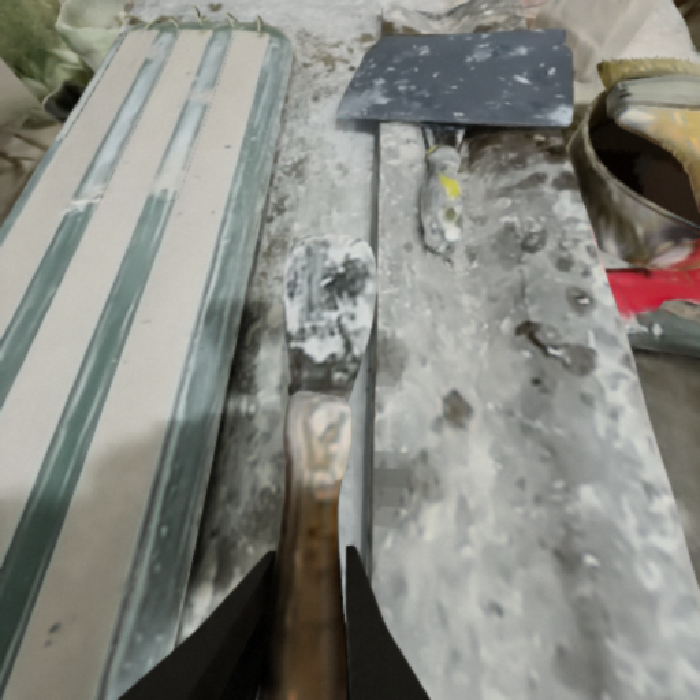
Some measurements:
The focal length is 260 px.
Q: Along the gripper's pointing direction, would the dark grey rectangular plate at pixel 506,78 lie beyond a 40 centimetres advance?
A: No.
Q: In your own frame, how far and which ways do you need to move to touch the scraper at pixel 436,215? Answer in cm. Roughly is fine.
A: Seen from the gripper's frame, the fingertips reach the scraper at pixel 436,215 by moving 8 centimetres to the right, 16 centimetres up and 13 centimetres forward.
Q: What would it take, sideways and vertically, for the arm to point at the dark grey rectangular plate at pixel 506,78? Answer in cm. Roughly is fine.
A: The lateral and vertical move bringing the gripper in line with the dark grey rectangular plate at pixel 506,78 is 16 centimetres to the right and 31 centimetres up.
